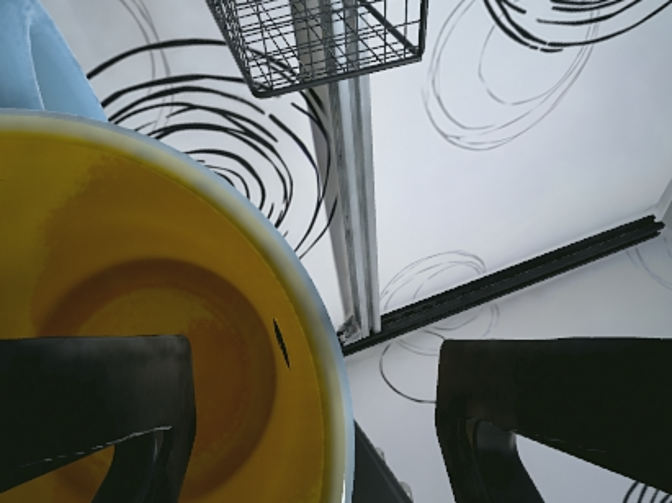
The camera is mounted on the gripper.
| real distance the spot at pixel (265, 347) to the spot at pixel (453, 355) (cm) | 10.1 |
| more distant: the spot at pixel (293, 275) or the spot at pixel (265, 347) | spot at pixel (265, 347) |
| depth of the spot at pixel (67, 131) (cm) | 6.2 |
